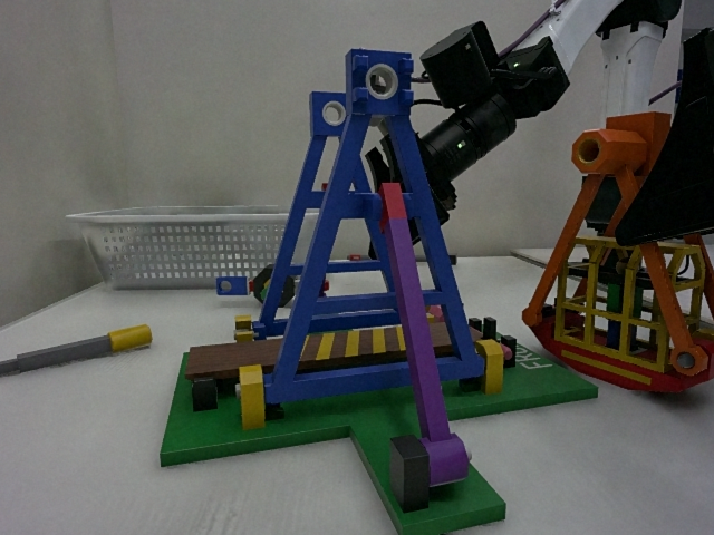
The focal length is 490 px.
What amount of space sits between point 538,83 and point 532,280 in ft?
1.03

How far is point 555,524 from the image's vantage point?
0.21 meters

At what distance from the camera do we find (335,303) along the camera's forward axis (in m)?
0.28

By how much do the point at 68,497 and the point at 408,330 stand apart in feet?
0.59

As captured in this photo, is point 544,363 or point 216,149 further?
point 216,149

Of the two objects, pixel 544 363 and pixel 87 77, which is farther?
pixel 87 77

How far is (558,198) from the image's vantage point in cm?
98.1

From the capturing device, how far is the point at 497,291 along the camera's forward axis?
0.65 m

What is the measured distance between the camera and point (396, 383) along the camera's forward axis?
0.30 meters

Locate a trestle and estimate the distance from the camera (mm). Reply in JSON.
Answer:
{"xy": [334, 100], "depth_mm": 382}

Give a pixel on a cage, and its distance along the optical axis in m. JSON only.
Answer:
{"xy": [657, 334], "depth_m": 0.354}

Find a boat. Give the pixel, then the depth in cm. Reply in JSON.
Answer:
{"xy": [611, 369], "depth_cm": 34.6}

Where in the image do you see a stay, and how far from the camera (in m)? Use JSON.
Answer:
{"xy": [395, 232], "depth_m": 0.247}

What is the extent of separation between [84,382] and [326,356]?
0.19 meters

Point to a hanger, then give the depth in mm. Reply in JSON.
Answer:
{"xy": [624, 143], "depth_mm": 305}

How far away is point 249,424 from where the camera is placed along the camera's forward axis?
0.28 meters

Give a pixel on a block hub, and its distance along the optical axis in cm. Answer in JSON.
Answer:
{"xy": [240, 288], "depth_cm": 58.8}

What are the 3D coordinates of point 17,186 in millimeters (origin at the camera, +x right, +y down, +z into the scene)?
(-403, -96, 594)

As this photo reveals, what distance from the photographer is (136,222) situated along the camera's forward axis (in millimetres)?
643

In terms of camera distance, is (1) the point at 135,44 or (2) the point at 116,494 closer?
(2) the point at 116,494

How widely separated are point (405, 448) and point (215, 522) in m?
0.09

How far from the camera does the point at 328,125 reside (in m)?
0.38

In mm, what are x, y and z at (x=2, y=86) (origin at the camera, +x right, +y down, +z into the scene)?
(-404, -207, 572)
